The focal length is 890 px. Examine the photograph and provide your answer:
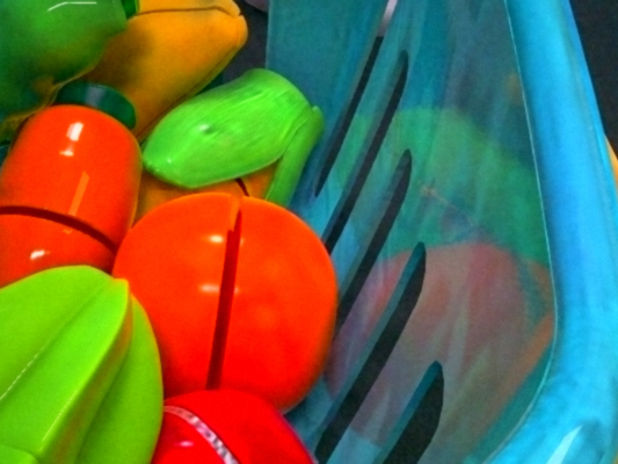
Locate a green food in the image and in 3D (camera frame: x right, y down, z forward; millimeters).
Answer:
(220, 122), at (-24, -30, 246)

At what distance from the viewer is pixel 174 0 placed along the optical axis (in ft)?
0.828

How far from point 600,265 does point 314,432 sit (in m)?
0.132

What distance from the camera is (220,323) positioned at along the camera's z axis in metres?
0.202

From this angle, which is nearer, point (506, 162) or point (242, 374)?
point (506, 162)

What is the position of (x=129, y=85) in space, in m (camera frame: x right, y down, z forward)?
(-0.052, -0.042, 0.257)

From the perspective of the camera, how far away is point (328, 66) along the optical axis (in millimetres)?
279

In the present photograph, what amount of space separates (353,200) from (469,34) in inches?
5.46

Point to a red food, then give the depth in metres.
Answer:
(233, 420), 0.173 metres

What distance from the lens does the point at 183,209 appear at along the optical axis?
0.207 m

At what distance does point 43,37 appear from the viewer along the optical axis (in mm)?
224

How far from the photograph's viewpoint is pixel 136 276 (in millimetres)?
199

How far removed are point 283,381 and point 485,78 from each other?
8.7cm

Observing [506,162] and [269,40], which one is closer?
[506,162]

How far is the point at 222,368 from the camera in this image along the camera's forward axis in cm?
19.6

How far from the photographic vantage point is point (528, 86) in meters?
0.128

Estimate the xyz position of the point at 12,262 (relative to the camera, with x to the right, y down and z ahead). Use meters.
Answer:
(-0.068, 0.007, 0.203)

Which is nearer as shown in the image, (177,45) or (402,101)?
(402,101)

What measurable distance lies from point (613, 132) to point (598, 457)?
269 millimetres
